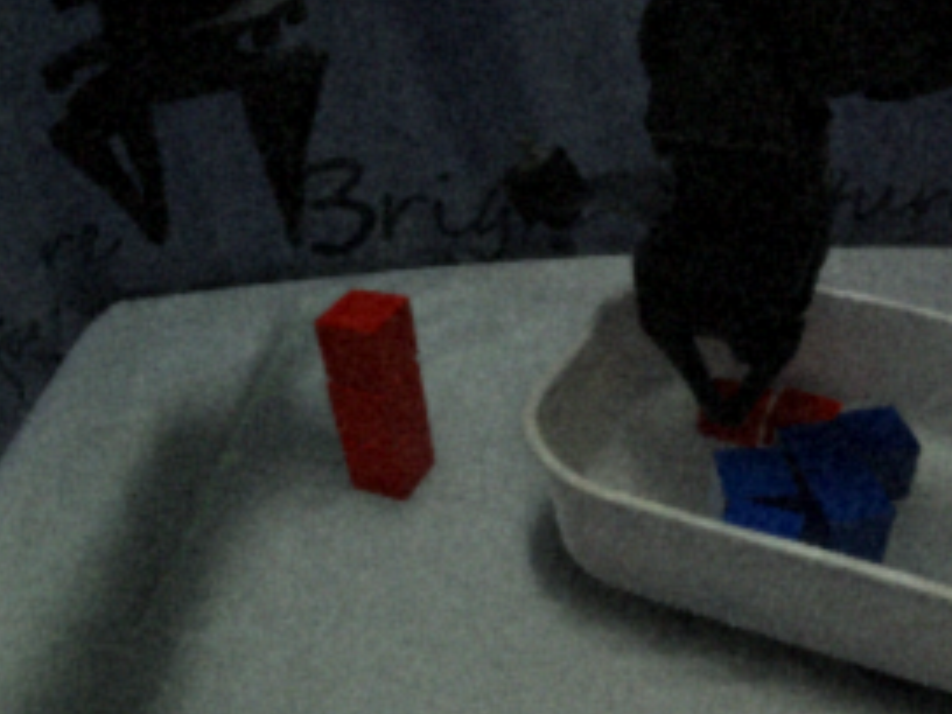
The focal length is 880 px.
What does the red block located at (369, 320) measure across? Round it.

In reality, the red block located at (369, 320) is 4 centimetres wide.

